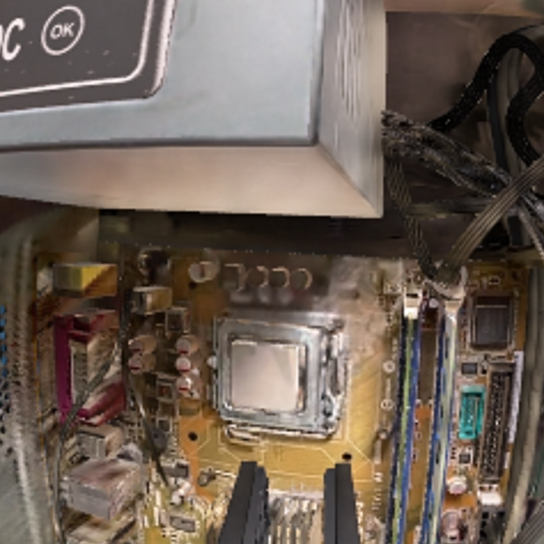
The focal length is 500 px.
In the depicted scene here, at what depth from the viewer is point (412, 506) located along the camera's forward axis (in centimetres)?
19.9

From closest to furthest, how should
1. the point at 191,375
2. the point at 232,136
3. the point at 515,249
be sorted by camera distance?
the point at 232,136
the point at 515,249
the point at 191,375

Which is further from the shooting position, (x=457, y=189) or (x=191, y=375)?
(x=191, y=375)

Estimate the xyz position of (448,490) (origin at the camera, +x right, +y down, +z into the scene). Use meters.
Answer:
(0.071, 0.094, 0.187)

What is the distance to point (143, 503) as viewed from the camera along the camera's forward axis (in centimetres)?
23.6

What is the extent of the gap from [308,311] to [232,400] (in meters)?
0.051

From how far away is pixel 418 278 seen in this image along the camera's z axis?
0.194 metres

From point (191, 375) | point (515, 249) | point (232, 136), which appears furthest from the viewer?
point (191, 375)

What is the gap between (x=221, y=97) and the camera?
5.8 cm

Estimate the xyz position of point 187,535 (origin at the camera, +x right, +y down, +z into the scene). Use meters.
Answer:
(-0.046, 0.136, 0.230)

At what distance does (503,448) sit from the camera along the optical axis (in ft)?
0.589

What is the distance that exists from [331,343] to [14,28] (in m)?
0.164

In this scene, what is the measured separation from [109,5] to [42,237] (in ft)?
0.531

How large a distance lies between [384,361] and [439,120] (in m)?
0.100

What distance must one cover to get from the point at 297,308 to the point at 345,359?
2.9 cm

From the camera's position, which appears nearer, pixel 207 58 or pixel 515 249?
pixel 207 58

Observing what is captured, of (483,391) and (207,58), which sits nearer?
(207,58)

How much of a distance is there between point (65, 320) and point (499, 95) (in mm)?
211

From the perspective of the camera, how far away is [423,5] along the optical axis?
0.622 ft

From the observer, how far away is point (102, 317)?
21.8 centimetres

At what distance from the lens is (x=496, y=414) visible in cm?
18.7

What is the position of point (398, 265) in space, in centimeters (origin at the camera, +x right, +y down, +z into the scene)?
(5.1, -0.2, 19.6)

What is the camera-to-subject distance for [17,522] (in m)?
0.182
